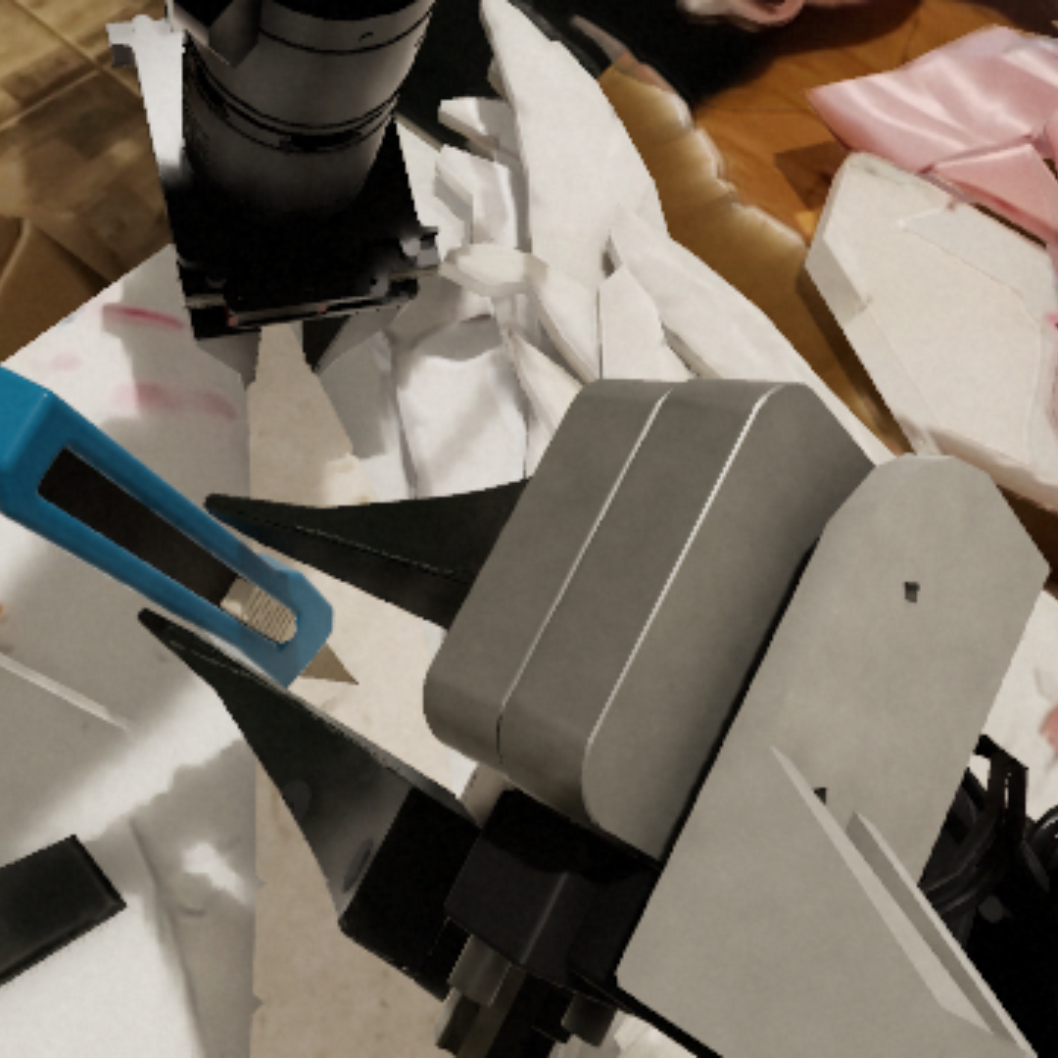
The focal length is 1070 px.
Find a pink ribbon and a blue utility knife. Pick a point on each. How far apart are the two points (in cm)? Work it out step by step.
Pink ribbon: at (930, 127), depth ≈ 53.1 cm
Blue utility knife: at (66, 459), depth ≈ 17.7 cm
Gap in the image plane ≈ 35.9 cm
Depth gap = 53.1 - 17.7 = 35.4 cm
Straight-line distance = sqrt(gap in the image plane^2 + depth gap^2) = sqrt(35.9^2 + 35.4^2) = 50.4 cm
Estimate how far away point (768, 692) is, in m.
0.087
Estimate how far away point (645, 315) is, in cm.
38.6
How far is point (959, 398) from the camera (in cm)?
46.9
